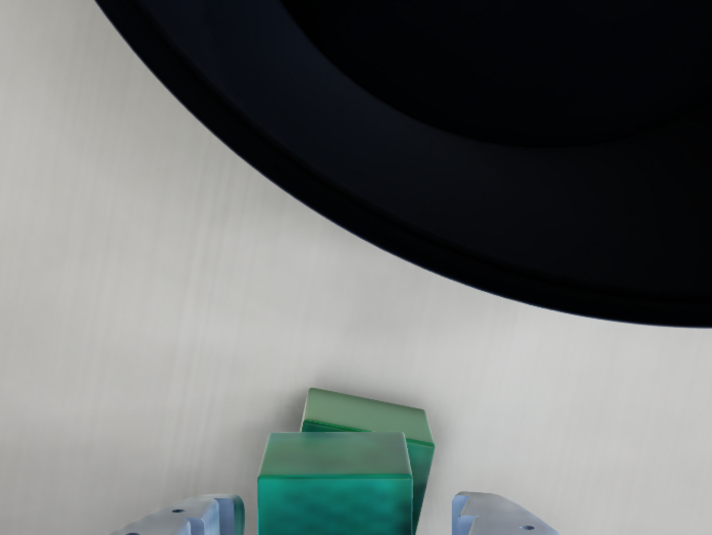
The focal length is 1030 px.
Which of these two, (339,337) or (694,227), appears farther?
(339,337)

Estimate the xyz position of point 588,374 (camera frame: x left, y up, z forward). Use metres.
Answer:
(-0.039, -0.018, 0.175)

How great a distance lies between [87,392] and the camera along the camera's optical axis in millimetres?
175

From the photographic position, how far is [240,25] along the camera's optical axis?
0.118m

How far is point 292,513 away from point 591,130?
0.247 feet

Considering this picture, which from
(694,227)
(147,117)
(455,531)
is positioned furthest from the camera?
(147,117)

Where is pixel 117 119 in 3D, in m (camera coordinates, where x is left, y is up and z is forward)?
(0.039, 0.024, 0.169)

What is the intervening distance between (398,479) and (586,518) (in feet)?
0.189

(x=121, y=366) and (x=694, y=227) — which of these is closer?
(x=694, y=227)

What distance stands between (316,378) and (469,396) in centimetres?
2.6

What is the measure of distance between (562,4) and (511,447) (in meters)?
0.074

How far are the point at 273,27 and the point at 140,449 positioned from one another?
0.078 meters

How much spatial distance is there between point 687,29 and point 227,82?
3.74 inches

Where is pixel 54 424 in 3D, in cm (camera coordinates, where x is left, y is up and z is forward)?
(5.0, -2.6, 17.5)

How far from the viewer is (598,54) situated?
0.527ft

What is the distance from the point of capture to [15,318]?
0.567 ft

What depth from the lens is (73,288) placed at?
0.565 ft

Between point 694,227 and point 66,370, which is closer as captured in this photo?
point 694,227

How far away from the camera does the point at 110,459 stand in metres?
0.176

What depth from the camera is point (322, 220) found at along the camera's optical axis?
0.171m

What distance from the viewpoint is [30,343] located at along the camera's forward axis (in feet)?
0.569

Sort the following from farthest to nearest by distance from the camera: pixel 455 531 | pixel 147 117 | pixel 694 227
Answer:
pixel 147 117
pixel 455 531
pixel 694 227

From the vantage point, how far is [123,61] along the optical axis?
0.550 feet
